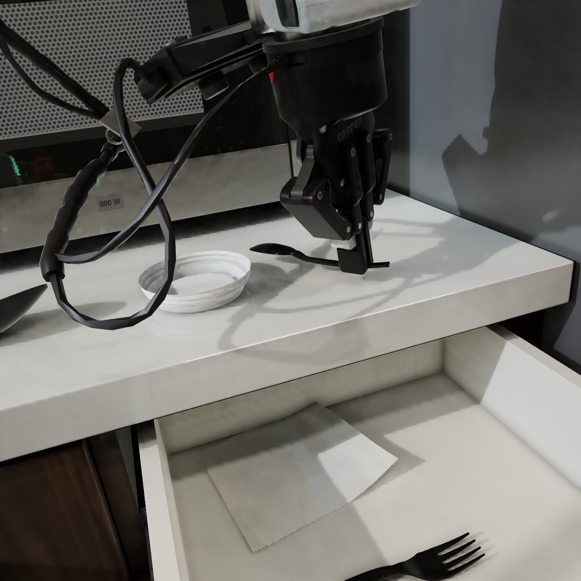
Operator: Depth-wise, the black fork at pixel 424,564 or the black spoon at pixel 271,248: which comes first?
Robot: The black fork.
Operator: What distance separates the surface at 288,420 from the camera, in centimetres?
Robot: 51.0 cm.
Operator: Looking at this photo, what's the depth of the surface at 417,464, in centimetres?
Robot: 44.3 cm.
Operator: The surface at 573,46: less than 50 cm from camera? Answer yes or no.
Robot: Yes.
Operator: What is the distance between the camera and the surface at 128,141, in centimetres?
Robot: 29.3 cm.
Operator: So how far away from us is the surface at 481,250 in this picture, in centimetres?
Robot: 46.6 cm.
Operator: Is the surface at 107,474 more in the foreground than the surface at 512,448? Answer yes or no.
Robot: Yes.
